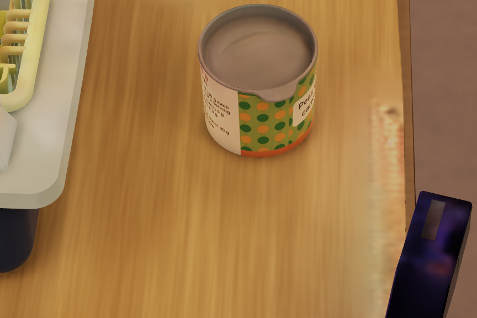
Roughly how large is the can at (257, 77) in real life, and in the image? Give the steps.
Physical size: about 8.3 cm
Edges: (257, 4), (257, 157)
Apparent size = 157 - 4 = 153 px
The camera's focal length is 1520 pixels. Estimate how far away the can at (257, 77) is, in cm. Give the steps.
Distance = focal length * physical size / apparent size = 1520 * 8.3 / 153 = 82.5 cm
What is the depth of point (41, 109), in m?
0.740
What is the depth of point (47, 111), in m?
0.739
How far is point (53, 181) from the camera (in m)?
0.712
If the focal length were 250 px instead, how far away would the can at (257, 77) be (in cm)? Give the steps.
Distance = focal length * physical size / apparent size = 250 * 8.3 / 153 = 13.6 cm
